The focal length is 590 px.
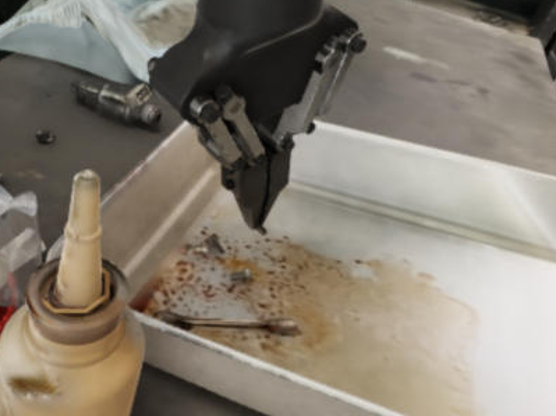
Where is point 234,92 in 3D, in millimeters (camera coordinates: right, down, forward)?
(-17, -45, 229)

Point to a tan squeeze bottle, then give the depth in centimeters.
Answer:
[84, 413], 17.9 centimeters

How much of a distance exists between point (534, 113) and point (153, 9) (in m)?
0.40

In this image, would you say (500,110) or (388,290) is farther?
(500,110)

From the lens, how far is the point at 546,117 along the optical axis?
2.105 ft

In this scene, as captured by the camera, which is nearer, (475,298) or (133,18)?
(475,298)

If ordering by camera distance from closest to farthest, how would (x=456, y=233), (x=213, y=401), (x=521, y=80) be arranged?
(x=213, y=401) < (x=456, y=233) < (x=521, y=80)

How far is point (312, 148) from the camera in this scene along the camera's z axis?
0.40 metres

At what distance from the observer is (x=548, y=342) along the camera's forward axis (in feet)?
1.06

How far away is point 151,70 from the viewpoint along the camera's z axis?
234 millimetres

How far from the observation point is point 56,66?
487 millimetres

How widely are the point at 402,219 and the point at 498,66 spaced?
16.55 inches

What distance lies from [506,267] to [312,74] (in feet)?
0.61

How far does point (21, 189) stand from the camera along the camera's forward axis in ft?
1.18

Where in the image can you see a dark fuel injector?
(103,96)

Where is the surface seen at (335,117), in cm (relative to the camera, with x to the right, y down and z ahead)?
(5.0, -8.1, 53.3)

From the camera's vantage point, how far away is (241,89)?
0.774 feet

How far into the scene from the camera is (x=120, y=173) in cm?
39.6

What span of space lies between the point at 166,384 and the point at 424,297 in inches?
5.91
